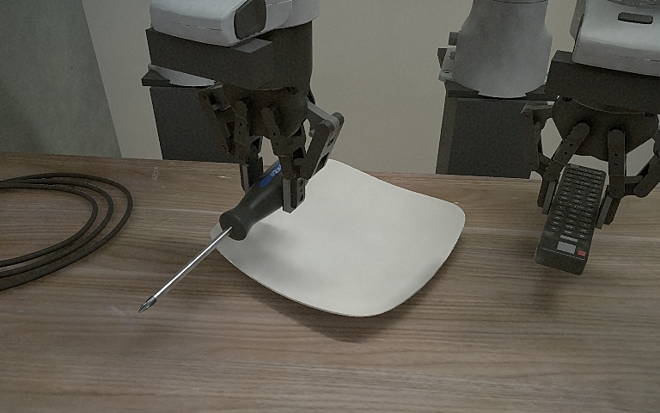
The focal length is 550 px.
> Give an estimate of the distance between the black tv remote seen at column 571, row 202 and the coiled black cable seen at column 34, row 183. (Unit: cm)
59.5 cm
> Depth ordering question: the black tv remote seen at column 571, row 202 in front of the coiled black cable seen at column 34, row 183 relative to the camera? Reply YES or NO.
YES
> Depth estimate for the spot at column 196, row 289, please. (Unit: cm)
51.4 cm
